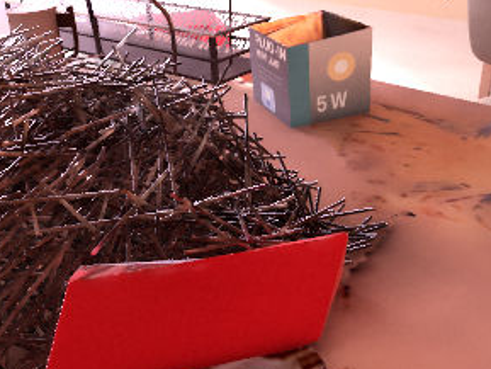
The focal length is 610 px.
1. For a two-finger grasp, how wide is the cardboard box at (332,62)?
17.3 cm.
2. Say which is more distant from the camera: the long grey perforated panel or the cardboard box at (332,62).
The long grey perforated panel.
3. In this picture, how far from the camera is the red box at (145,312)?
40.4 cm.
